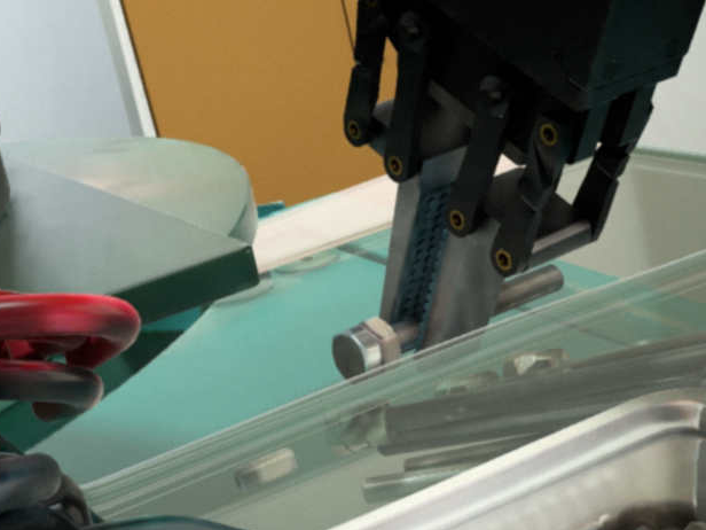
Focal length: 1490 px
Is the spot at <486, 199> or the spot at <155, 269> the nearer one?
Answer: The spot at <155, 269>.
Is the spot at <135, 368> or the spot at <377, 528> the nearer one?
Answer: The spot at <135, 368>.
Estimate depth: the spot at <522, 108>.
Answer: Around 410 mm.
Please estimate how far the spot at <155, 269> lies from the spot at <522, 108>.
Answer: Around 145 mm.
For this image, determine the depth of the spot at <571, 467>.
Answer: Around 407 mm.
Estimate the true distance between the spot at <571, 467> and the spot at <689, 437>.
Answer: Around 35 mm.
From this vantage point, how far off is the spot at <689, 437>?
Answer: Around 413 mm.
